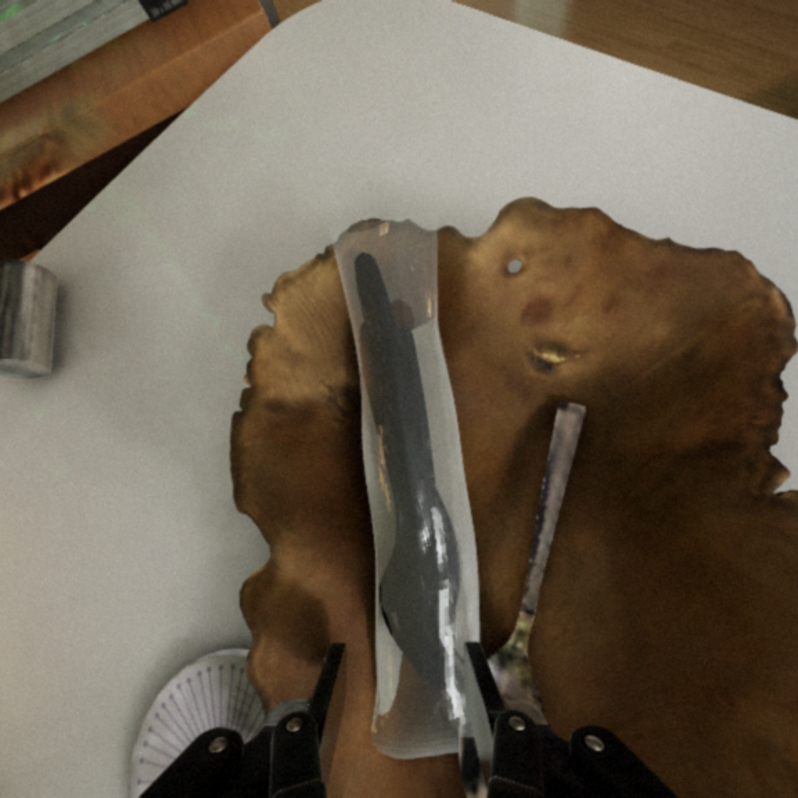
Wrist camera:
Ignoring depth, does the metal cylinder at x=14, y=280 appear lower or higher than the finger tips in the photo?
higher

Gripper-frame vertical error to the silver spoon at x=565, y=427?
up: 3.8 inches

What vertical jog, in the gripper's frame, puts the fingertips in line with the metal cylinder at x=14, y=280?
up: 7.9 inches

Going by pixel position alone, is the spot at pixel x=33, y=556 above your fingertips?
yes

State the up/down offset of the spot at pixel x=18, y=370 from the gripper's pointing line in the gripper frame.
up: 5.4 inches

